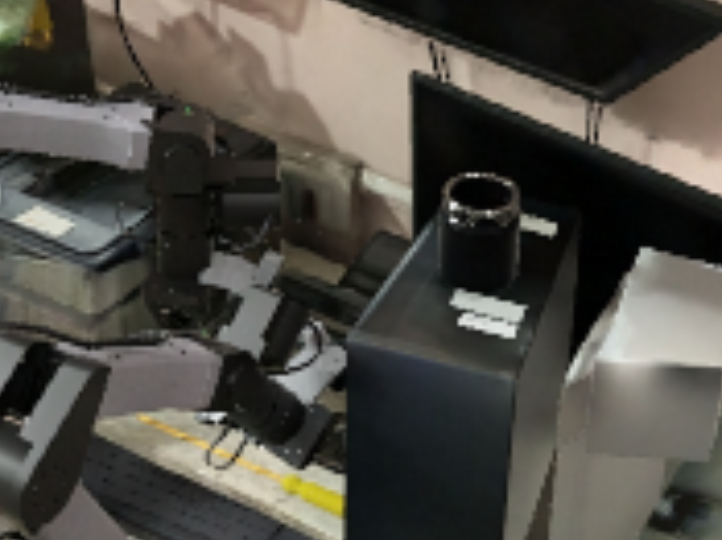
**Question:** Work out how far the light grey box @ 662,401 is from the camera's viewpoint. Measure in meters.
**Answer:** around 1.2 m

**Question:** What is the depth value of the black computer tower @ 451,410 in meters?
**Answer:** around 1.2 m

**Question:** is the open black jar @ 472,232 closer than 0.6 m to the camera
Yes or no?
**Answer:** no

